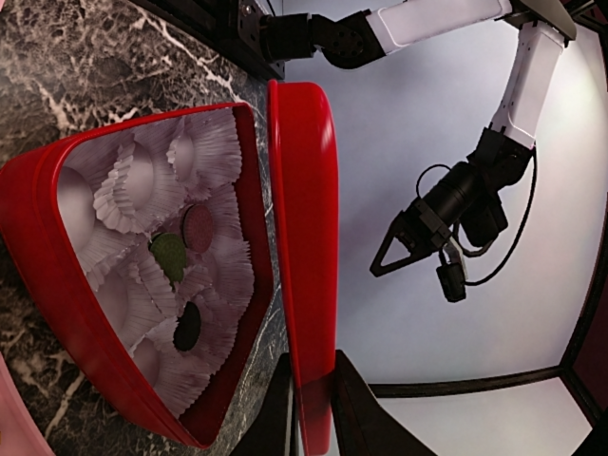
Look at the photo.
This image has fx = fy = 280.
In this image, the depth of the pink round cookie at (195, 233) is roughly 21.2 cm.
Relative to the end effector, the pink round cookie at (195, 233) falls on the left.
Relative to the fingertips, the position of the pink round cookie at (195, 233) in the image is higher.
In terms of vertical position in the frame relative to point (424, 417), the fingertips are further up.
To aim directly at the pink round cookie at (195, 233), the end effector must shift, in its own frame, down.
